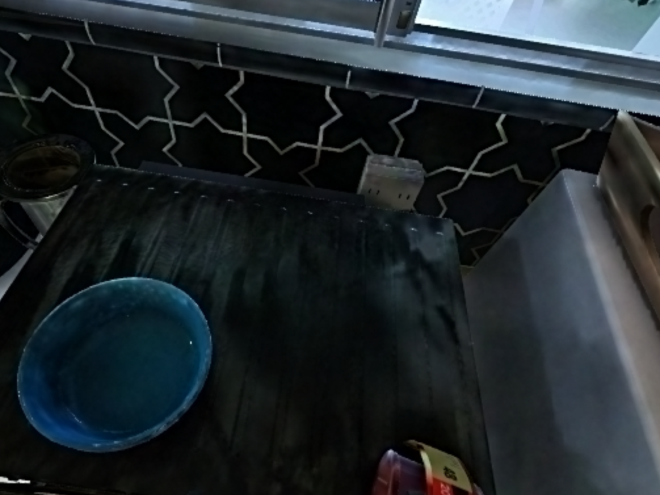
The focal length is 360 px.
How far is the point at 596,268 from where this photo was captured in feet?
1.12

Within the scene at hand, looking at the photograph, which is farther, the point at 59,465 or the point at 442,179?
the point at 442,179

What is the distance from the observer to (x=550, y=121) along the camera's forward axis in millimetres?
468

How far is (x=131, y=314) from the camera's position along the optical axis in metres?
0.27

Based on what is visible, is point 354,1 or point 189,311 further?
point 354,1

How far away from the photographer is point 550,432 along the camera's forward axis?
1.117ft

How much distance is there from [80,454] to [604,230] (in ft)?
1.58

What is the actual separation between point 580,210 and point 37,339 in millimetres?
478

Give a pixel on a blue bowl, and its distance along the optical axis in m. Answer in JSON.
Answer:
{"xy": [74, 390], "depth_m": 0.235}

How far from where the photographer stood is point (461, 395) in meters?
0.30

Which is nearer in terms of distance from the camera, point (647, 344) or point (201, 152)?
point (647, 344)

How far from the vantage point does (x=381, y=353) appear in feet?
1.02

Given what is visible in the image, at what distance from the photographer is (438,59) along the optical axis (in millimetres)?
471

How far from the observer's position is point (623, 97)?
1.561 feet

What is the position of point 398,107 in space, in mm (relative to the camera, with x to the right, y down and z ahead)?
(81, -172, 465)

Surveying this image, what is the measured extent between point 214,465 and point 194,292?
142 millimetres

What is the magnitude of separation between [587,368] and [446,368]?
0.382 ft

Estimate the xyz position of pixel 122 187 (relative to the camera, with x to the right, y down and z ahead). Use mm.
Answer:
(-224, -64, 373)
